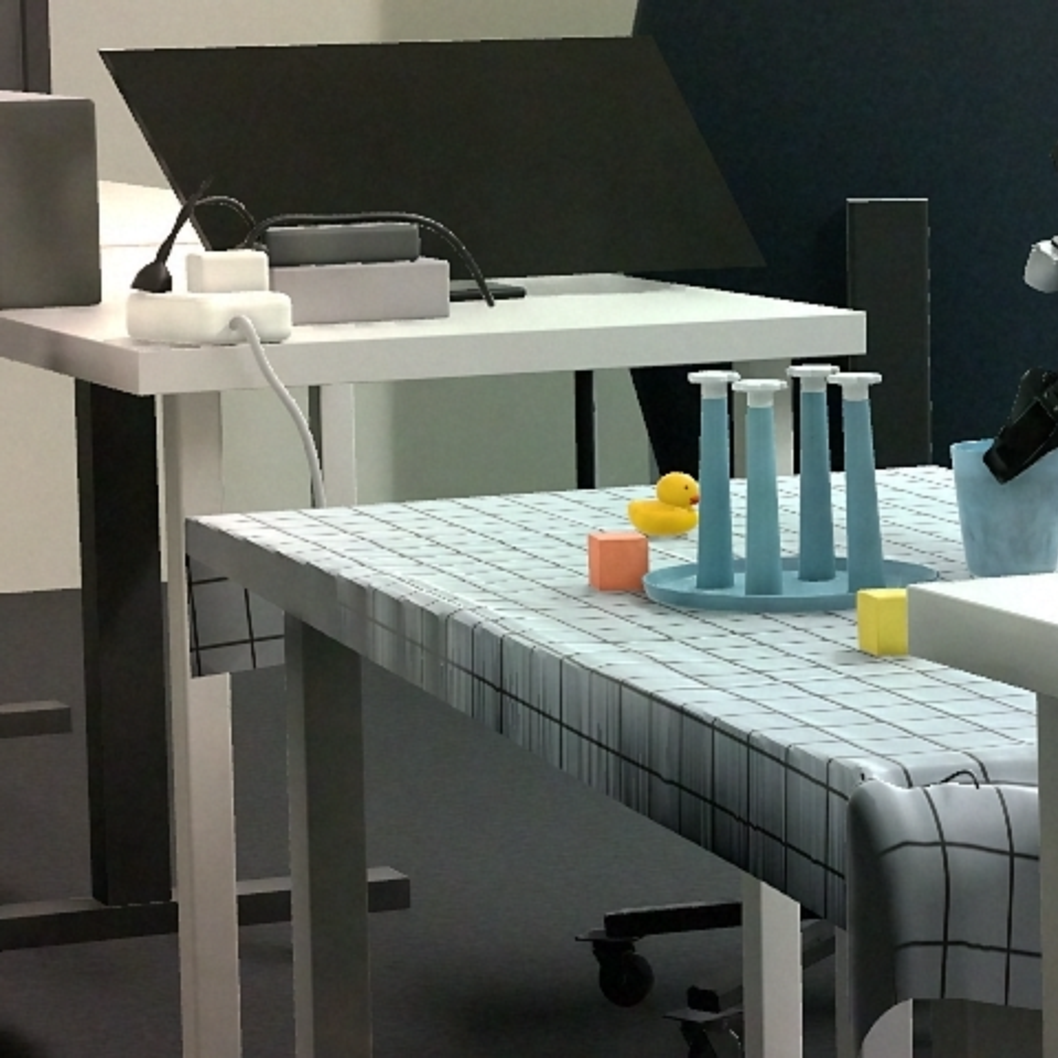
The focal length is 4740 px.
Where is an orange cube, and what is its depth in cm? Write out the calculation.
Position in the image: (631, 558)
Opposite edges: (589, 560), (647, 560)
Apparent size = 647 - 589 = 58 px
True size ≈ 3.7 cm
Depth = focal length * true size / apparent size = 4740 * 3.7 / 58 = 302.4 cm
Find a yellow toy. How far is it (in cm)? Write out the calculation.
Position in the image: (649, 516)
Opposite edges: (663, 478), (663, 535)
Apparent size = 535 - 478 = 57 px
True size ≈ 3.9 cm
Depth = focal length * true size / apparent size = 4740 * 3.9 / 57 = 324.3 cm
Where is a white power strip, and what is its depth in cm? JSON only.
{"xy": [155, 300], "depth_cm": 358.1}
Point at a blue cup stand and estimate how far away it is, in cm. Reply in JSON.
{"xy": [754, 576], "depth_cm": 286.9}
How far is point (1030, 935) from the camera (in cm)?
230.0
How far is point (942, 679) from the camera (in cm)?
257.9
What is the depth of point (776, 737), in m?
2.399
